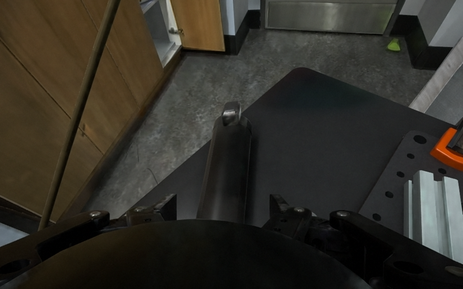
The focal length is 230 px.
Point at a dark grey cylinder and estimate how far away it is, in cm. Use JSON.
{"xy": [226, 190], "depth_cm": 18.3}
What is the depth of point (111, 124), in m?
1.114
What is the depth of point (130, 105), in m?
1.225
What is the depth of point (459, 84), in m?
0.512
